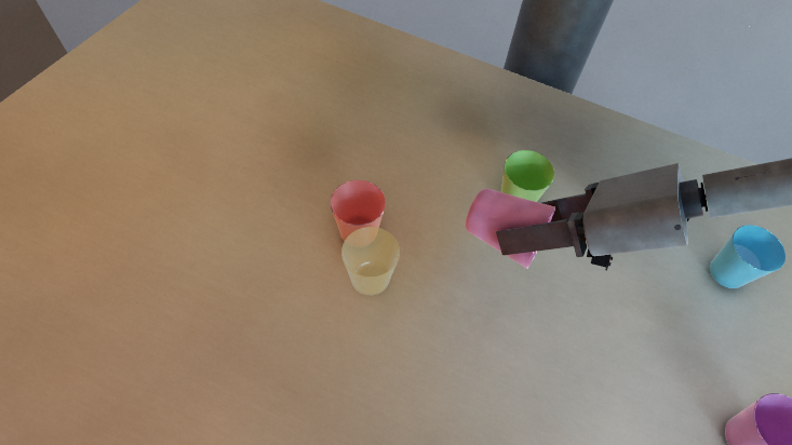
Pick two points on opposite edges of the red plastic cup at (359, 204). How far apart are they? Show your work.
Physical span ≈ 7.6 cm
Edges: (333, 215), (384, 196)
Apparent span = sqrt((384 - 333)^2 + (215 - 196)^2) = 54 px
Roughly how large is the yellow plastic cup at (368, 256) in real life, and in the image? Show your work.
Physical span ≈ 9.3 cm
Edges: (355, 289), (380, 227)
Apparent span = sqrt((380 - 355)^2 + (289 - 227)^2) = 67 px
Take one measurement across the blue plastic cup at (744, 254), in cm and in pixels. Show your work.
Physical span ≈ 7.2 cm
Edges: (734, 232), (756, 279)
Apparent span = sqrt((756 - 734)^2 + (279 - 232)^2) = 52 px
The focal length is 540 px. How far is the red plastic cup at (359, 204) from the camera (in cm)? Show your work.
Distance = focal length * physical span / apparent span = 540 * 7.6 / 54 = 76.0 cm
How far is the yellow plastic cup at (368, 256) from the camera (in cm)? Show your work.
Distance = focal length * physical span / apparent span = 540 * 9.3 / 67 = 75.0 cm
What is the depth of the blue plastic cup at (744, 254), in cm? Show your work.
Distance = focal length * physical span / apparent span = 540 * 7.2 / 52 = 74.8 cm
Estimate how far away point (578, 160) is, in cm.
91.8
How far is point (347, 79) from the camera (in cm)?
96.5
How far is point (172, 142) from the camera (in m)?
0.858
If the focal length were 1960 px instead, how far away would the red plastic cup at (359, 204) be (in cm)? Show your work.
Distance = focal length * physical span / apparent span = 1960 * 7.6 / 54 = 275.9 cm
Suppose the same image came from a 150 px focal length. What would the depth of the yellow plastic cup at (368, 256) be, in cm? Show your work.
Distance = focal length * physical span / apparent span = 150 * 9.3 / 67 = 20.8 cm
